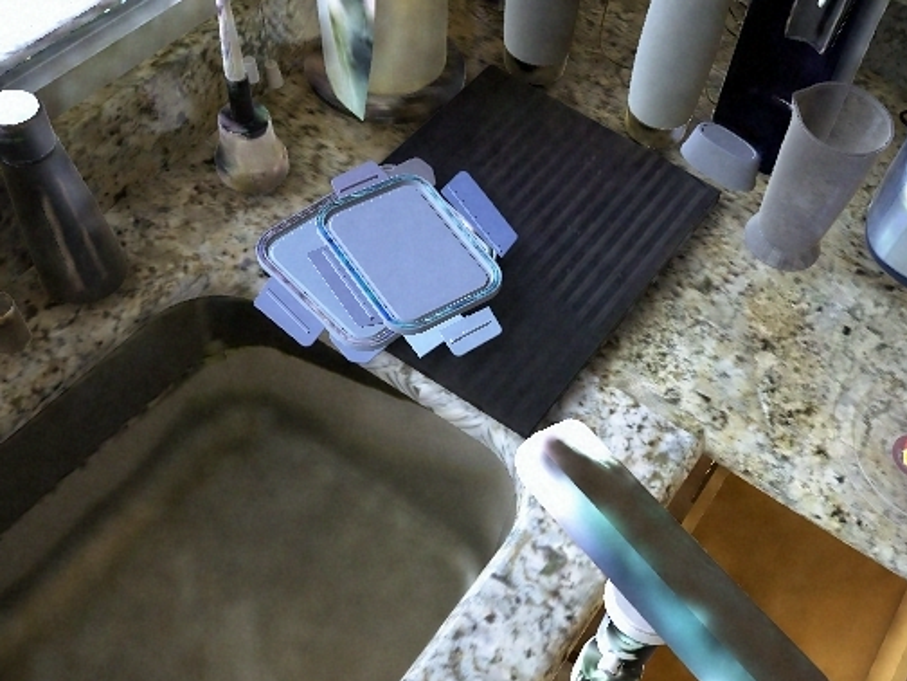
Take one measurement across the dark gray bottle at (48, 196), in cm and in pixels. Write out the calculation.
Actual size: about 6.0 cm
Edges: (16, 213), (82, 180)
Size in the image = sqrt((82 - 16)^2 + (213 - 180)^2) = 74 px
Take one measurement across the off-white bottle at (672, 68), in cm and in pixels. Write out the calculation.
Actual size: about 8.1 cm
Edges: (635, 58), (706, 78)
Size in the image = sqrt((706 - 635)^2 + (78 - 58)^2) = 74 px
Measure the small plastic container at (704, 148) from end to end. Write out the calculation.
Actual size: about 9.1 cm
Edges: (689, 136), (756, 176)
Size in the image = sqrt((756 - 689)^2 + (176 - 136)^2) = 78 px
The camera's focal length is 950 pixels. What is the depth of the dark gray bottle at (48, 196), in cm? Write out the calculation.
Depth = focal length * actual size / size in the image = 950 * 6.0 / 74 = 77.0 cm
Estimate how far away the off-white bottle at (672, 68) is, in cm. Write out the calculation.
Depth = focal length * actual size / size in the image = 950 * 8.1 / 74 = 104.0 cm
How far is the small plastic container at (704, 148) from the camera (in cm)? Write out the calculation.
Depth = focal length * actual size / size in the image = 950 * 9.1 / 78 = 110.8 cm
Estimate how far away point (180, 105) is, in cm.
95.9
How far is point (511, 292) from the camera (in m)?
0.96
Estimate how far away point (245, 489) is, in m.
1.07
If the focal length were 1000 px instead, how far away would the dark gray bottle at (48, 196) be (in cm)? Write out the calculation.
Depth = focal length * actual size / size in the image = 1000 * 6.0 / 74 = 81.1 cm
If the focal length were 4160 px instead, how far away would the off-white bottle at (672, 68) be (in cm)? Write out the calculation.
Depth = focal length * actual size / size in the image = 4160 * 8.1 / 74 = 455.4 cm
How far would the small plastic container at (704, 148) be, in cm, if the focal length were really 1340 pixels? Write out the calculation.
Depth = focal length * actual size / size in the image = 1340 * 9.1 / 78 = 156.3 cm
